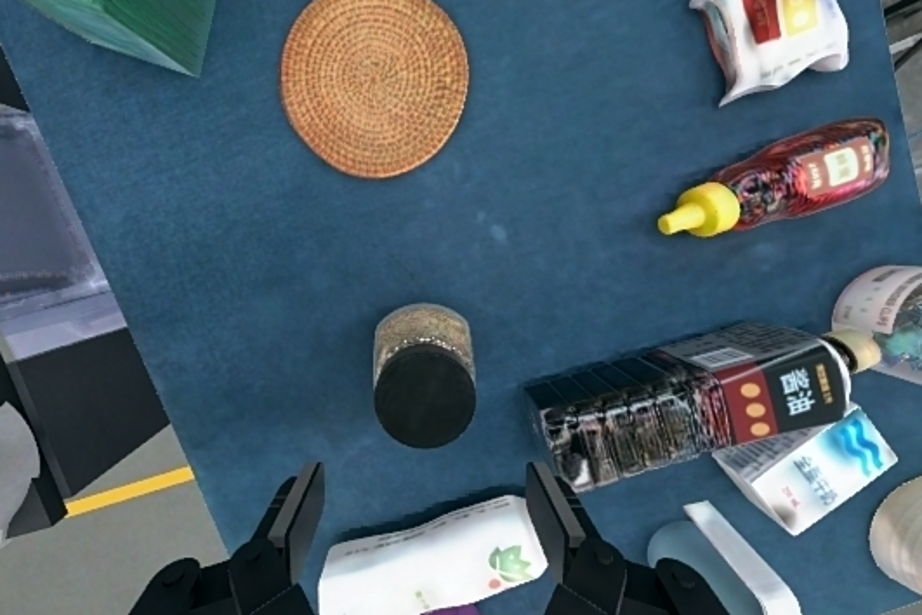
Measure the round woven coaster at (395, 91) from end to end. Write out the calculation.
True size ~ 15.7 cm
Opposite edges: (305, 8), (442, 145)
Size in pixels = sqrt((442 - 305)**2 + (145 - 8)**2) = 194 px
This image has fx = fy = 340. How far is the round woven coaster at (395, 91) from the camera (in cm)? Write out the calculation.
Distance from the camera = focal length * true size / size in pixels = 340 * 15.7 / 194 = 27.5 cm
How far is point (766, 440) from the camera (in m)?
0.294
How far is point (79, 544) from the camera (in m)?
1.119
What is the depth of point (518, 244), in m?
0.299
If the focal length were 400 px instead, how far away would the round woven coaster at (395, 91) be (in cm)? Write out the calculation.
Distance from the camera = focal length * true size / size in pixels = 400 * 15.7 / 194 = 32.4 cm
